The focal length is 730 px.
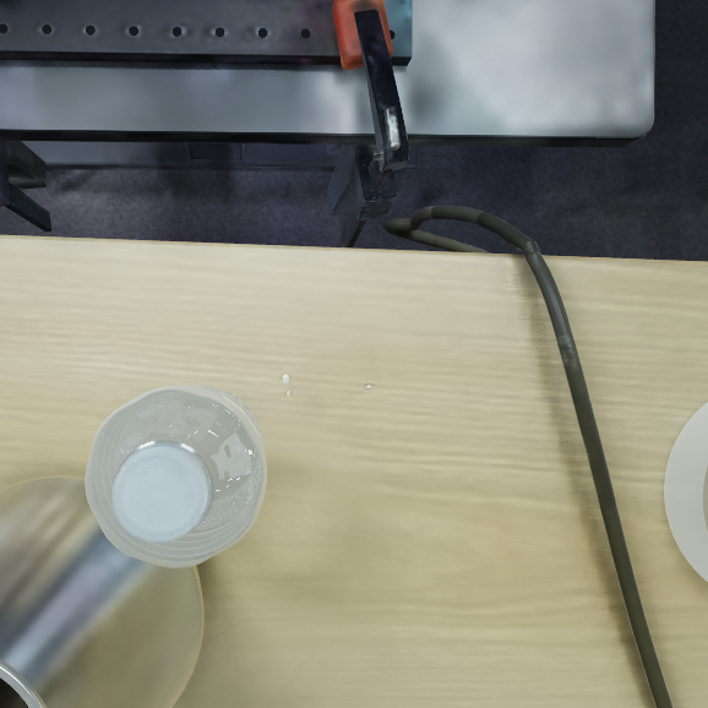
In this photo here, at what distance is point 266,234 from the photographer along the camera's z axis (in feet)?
3.84

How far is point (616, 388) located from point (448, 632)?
164mm

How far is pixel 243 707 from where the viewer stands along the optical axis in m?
0.39

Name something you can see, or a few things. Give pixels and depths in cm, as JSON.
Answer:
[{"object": "dark cable", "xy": [545, 279], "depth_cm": 40.3}, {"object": "clear water bottle", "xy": [228, 423], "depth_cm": 24.1}]

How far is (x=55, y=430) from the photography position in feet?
1.26

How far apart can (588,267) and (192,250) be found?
221 mm

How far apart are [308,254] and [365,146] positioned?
11.7cm

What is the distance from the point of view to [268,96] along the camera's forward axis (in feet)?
1.47

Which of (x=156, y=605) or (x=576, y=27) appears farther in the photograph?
(x=576, y=27)

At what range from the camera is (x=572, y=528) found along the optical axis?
41.9 centimetres

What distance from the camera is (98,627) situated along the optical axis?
0.25m

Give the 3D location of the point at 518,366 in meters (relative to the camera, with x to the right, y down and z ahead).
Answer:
(0.090, 0.008, 0.419)

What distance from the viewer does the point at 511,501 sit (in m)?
0.41

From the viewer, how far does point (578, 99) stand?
477 millimetres

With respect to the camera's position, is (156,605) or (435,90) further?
(435,90)

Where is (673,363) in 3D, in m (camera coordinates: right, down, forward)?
(0.176, 0.006, 0.431)

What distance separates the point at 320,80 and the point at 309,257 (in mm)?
124
